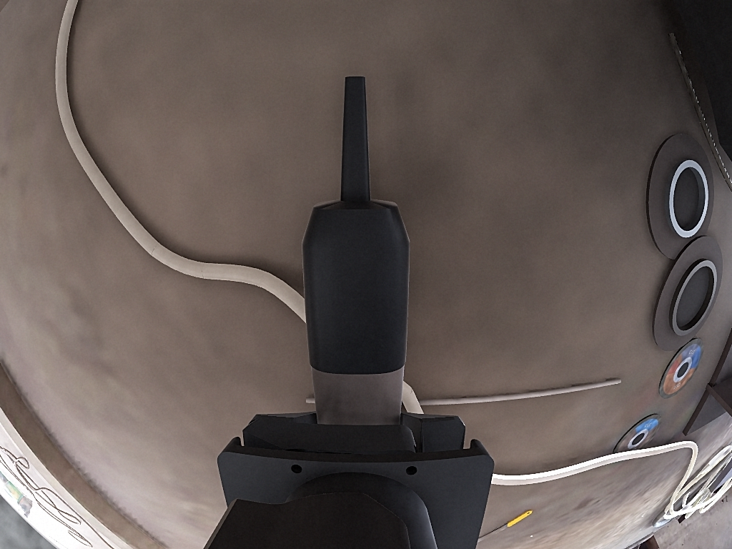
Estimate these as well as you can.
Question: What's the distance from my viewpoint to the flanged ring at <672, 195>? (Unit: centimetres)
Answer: Approx. 14.5 cm.

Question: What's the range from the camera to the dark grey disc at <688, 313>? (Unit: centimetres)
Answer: Approx. 18.0 cm.

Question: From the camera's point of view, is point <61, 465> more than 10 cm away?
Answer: Yes.

